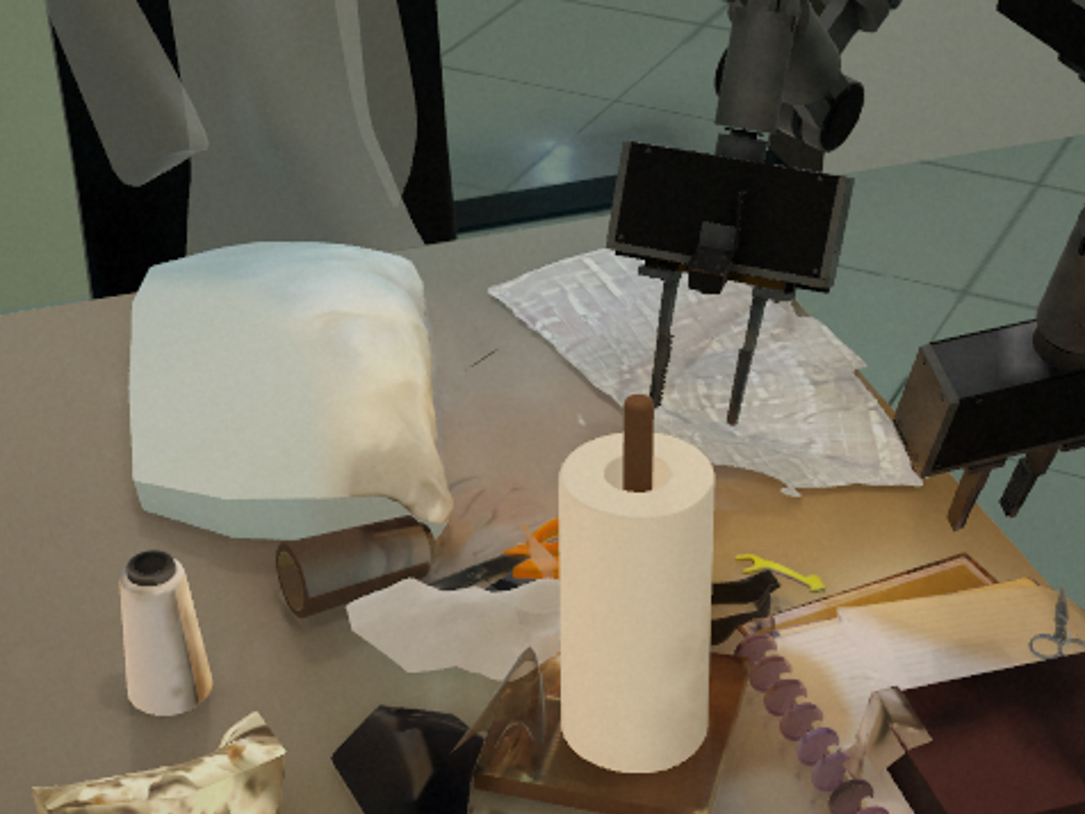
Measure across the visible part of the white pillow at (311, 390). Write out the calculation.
Physical size ~ 24.8 cm
Edges: (130, 393), (432, 388)
Size in the image = sqrt((432 - 130)**2 + (393 - 388)**2) = 302 px
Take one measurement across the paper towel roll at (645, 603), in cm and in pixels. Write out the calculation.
Physical size ~ 9.2 cm
Edges: (560, 603), (710, 603)
Size in the image = 710 - 560 = 150 px
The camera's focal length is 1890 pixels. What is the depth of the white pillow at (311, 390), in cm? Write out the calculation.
Distance from the camera = focal length * physical size / size in the image = 1890 * 24.8 / 302 = 155.2 cm
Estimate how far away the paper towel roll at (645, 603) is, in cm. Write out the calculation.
Distance from the camera = focal length * physical size / size in the image = 1890 * 9.2 / 150 = 115.9 cm
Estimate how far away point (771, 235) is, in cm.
131.4
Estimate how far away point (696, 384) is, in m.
1.599
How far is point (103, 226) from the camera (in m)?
1.937
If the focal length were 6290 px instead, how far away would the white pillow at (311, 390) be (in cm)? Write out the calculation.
Distance from the camera = focal length * physical size / size in the image = 6290 * 24.8 / 302 = 516.5 cm
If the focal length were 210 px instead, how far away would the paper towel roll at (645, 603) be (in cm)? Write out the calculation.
Distance from the camera = focal length * physical size / size in the image = 210 * 9.2 / 150 = 12.9 cm
